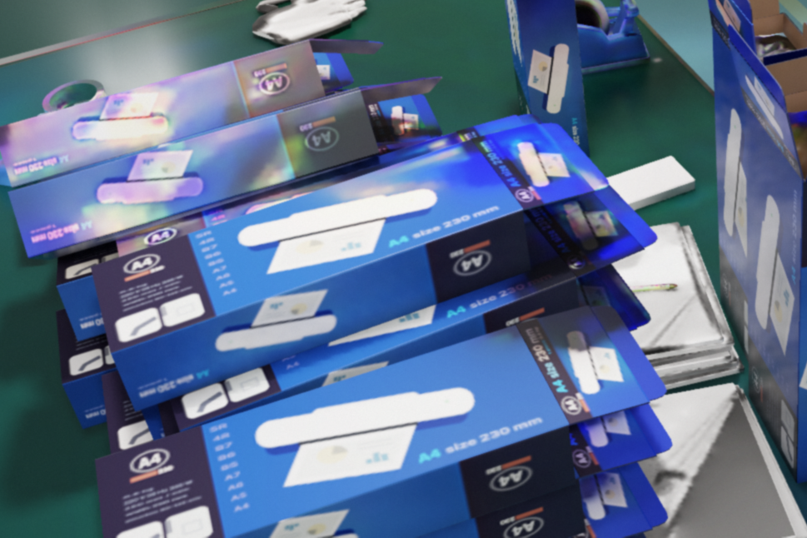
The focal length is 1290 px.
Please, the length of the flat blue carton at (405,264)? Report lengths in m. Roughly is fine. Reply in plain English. Looks like 0.4 m.
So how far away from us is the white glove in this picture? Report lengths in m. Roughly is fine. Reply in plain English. The camera is 2.2 m from the white glove.
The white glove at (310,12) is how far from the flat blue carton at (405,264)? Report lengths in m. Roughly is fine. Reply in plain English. Roughly 1.2 m.
